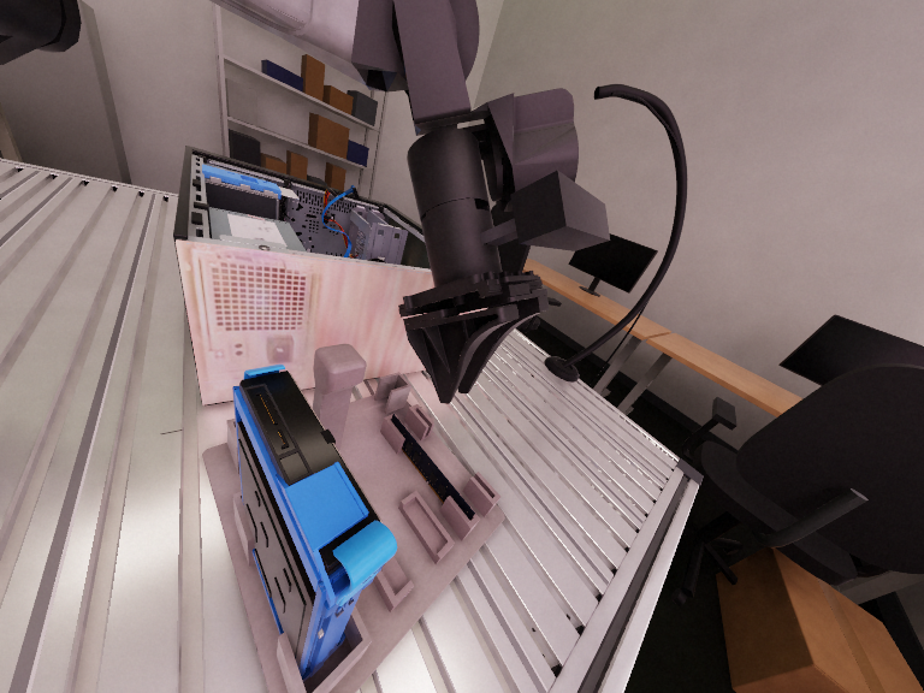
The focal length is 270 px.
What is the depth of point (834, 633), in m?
0.89
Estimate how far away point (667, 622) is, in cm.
102.8
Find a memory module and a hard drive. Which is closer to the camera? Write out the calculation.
Memory module: at (418, 454), depth: about 28.9 cm
Hard drive: at (284, 483), depth: about 10.6 cm
Depths: 10.6 < 28.9
Closer: hard drive
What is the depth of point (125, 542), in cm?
18.4
